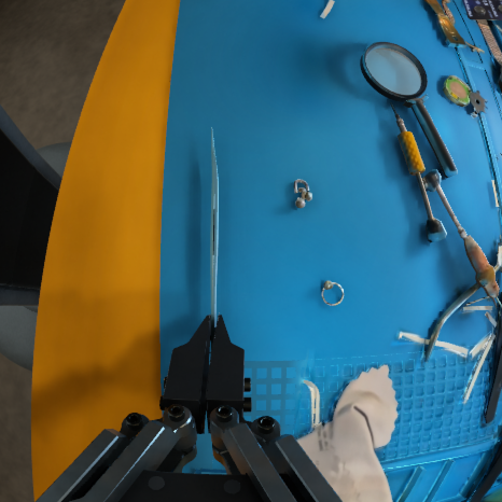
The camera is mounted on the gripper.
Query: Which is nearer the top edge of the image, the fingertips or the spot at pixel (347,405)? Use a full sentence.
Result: The fingertips are nearer the top of the image than the spot at pixel (347,405).
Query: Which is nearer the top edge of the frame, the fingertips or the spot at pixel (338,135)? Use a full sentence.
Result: The spot at pixel (338,135) is closer to the top edge than the fingertips.
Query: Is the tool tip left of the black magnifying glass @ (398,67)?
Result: yes
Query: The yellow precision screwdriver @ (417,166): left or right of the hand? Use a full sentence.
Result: For alignment with the yellow precision screwdriver @ (417,166), the direction of travel is right.
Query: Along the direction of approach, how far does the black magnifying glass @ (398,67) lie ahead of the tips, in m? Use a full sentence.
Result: Moving straight along its axis, the tool tip reaches the level of the black magnifying glass @ (398,67) after 0.101 meters.
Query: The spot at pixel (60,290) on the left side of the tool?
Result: yes
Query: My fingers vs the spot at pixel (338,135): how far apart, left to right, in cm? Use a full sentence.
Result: The lateral offset of the spot at pixel (338,135) from the gripper fingertips is 7.6 centimeters to the right.
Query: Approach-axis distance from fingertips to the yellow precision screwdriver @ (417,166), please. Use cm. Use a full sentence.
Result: In the gripper's forward direction, the gap from the tips to the yellow precision screwdriver @ (417,166) measures 5.8 centimeters.
